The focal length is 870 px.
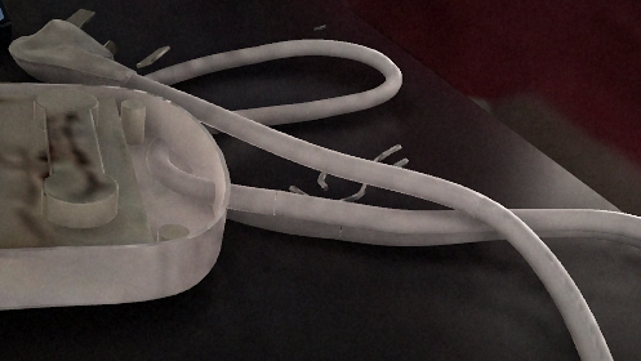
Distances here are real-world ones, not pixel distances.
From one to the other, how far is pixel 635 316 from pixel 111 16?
0.274 meters

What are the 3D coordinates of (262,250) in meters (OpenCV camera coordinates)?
(-0.016, 0.020, 0.246)

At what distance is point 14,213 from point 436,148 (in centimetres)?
17.6

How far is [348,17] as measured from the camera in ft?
1.595

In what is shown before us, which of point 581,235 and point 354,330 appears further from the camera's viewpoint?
point 581,235

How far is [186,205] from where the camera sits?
242 millimetres

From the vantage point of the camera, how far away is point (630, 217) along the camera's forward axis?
0.257m

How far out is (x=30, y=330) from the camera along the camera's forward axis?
0.198 meters

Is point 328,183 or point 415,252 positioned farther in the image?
point 328,183

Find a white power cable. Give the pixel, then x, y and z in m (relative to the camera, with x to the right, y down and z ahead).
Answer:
(319, 218), at (0.000, 0.010, 0.239)

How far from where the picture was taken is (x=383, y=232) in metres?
0.254

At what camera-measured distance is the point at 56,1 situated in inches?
16.24

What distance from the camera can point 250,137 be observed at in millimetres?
269

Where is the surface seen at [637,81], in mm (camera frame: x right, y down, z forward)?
(122, -38, 326)

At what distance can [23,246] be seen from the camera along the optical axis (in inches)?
7.60

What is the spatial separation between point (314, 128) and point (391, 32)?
158 mm

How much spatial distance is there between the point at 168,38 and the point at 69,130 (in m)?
0.173

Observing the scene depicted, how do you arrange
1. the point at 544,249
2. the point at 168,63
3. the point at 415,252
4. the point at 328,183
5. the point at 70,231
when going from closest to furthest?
the point at 70,231 → the point at 544,249 → the point at 415,252 → the point at 328,183 → the point at 168,63
